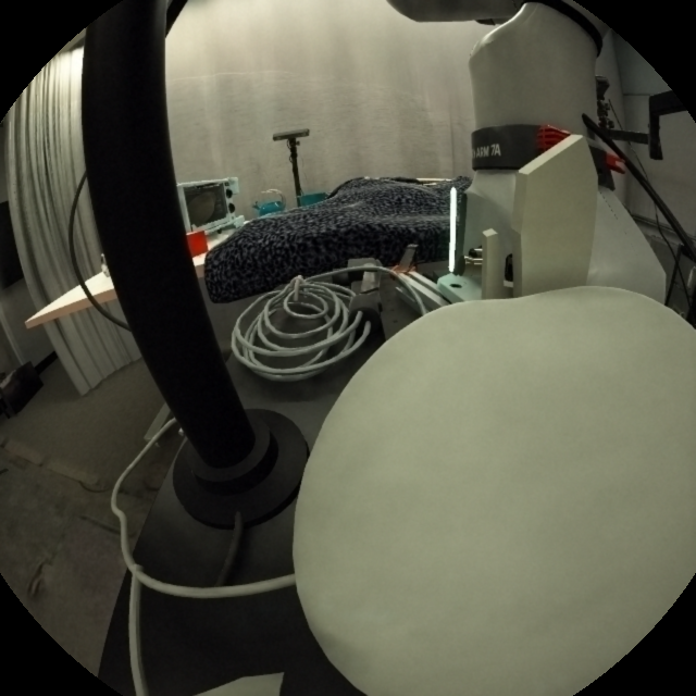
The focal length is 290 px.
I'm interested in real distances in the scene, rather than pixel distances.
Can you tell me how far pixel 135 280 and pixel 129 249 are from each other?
0.036ft

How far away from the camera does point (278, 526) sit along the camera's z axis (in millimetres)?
119

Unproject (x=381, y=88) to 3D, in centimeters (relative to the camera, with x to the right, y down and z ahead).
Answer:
(17.7, -138.6, 107.4)

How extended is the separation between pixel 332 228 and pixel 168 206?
0.385m

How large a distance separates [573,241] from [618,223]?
4.06 inches

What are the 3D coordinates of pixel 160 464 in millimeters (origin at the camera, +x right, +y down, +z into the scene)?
(-809, 504, 976)

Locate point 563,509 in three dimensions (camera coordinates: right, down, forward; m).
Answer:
(0.028, 0.021, 0.026)

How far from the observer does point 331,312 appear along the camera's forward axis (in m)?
0.324

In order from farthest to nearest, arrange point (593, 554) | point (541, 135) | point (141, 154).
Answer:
point (541, 135) → point (141, 154) → point (593, 554)

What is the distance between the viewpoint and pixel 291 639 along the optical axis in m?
0.070

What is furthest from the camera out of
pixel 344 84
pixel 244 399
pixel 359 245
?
pixel 344 84

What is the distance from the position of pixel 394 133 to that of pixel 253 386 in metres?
1.573

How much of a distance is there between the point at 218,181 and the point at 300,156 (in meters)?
0.691

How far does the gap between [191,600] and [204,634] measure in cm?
1.8

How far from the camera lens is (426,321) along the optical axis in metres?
0.062

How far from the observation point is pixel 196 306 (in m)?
0.099

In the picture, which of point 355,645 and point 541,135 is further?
point 541,135

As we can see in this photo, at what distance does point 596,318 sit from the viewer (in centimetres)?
4.7

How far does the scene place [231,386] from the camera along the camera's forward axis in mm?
125

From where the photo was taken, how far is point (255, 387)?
0.218 m

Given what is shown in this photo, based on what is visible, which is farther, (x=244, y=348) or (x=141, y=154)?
(x=244, y=348)

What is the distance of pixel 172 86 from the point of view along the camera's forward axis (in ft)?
3.089

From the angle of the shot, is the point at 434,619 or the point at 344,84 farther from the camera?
the point at 344,84
